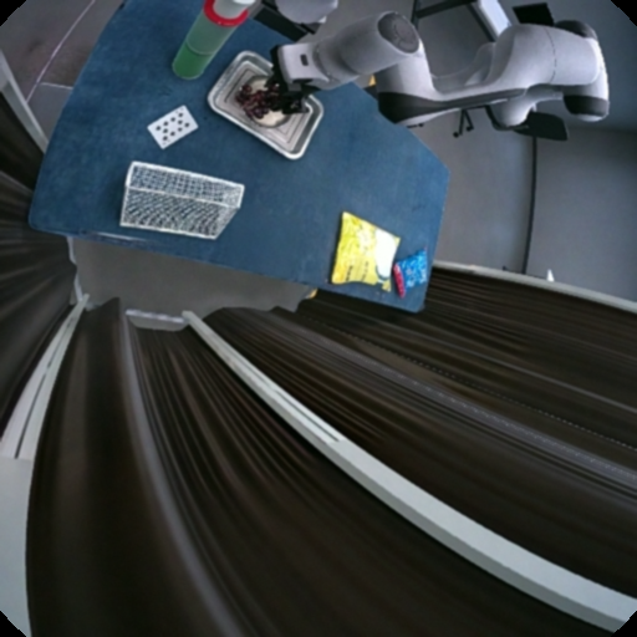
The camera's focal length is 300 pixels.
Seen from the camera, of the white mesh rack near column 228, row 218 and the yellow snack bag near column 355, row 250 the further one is the yellow snack bag.
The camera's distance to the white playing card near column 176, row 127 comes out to 43.5 cm.
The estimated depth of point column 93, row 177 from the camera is 37.3 cm.
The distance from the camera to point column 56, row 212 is 34.7 cm.
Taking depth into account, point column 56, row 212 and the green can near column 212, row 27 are 38.9 cm apart.
